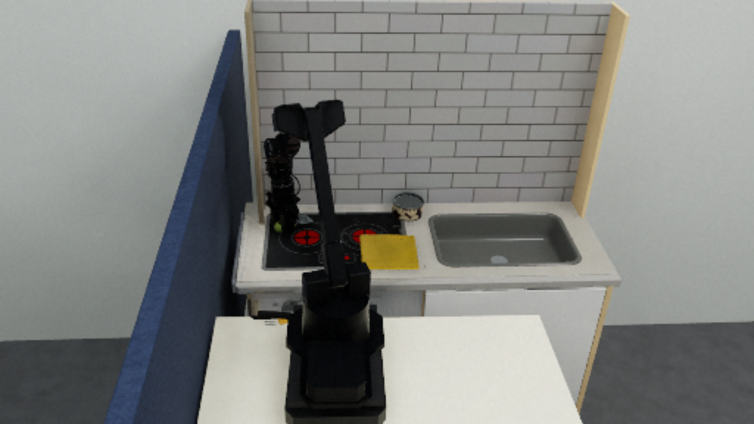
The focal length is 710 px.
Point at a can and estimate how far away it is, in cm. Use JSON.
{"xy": [413, 211], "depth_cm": 147.5}
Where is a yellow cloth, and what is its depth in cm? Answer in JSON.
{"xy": [398, 251], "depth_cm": 138.7}
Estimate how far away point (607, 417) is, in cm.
201.7
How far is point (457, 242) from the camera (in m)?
1.531
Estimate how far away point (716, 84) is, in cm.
189.9
